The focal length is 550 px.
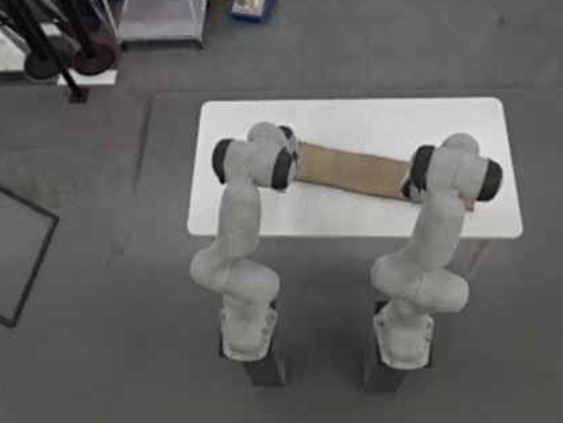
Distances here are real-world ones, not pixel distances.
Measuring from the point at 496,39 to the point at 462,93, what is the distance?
460mm

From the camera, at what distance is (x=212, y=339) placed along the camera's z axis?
2.63 m

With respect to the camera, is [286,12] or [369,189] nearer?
[369,189]

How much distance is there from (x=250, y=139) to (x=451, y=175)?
0.52 metres

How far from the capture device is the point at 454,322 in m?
2.60

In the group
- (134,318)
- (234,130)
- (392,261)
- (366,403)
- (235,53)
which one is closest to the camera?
(392,261)

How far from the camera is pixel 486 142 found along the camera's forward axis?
210.0 cm

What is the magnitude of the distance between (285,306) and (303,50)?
1606mm

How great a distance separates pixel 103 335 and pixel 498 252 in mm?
1981

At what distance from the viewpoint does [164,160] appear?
10.195 ft

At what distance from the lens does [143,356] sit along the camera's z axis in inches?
103.26

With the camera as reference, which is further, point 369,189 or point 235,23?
point 235,23

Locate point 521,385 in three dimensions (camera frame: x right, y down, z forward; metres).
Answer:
(1.064, 0.771, 2.452)

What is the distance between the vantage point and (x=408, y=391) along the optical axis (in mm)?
2473

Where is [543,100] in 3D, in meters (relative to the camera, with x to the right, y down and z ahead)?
(1.460, -0.617, 3.110)

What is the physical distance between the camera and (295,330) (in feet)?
8.63

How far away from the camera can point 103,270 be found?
2.83 metres
